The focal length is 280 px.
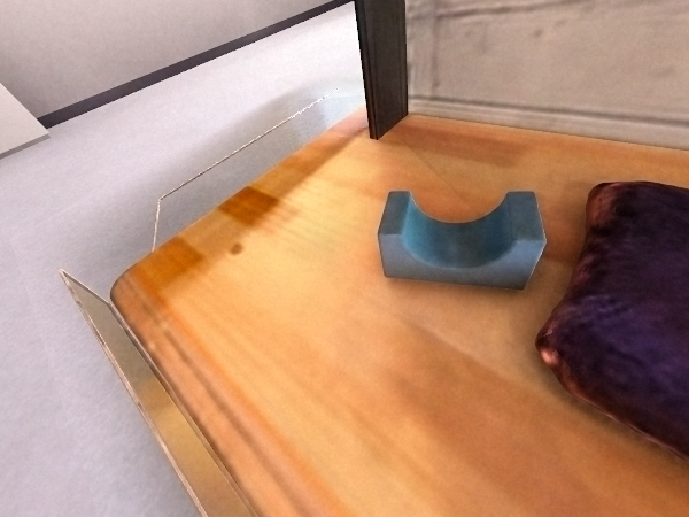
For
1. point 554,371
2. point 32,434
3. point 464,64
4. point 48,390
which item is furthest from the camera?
point 48,390

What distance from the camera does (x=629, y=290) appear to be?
0.084 meters

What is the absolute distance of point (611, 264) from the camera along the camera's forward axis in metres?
0.093

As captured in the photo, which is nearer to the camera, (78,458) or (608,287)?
(608,287)

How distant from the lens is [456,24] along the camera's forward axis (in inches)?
7.14

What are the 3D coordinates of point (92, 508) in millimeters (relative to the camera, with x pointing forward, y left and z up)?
(597, 507, -509)

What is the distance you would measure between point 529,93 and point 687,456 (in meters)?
0.197

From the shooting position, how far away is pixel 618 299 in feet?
0.275

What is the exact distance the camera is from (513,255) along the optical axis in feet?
0.333

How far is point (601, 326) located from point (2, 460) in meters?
1.179

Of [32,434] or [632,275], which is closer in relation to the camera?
[632,275]

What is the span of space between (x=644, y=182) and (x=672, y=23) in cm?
8.2

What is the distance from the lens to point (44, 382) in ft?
2.743

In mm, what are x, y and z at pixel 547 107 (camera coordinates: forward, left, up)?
(177, -134, 99)

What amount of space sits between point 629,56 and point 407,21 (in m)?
0.136

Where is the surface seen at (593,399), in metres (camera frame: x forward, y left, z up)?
(0.077, -0.072, -0.040)

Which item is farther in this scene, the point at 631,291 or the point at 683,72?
the point at 683,72

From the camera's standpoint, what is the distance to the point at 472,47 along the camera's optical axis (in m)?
0.184

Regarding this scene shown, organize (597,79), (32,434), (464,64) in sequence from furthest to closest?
(32,434), (464,64), (597,79)

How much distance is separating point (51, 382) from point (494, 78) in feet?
3.998

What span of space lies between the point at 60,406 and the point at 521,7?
1169mm

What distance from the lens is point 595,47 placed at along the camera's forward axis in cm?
14.6

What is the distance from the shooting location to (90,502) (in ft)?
1.986
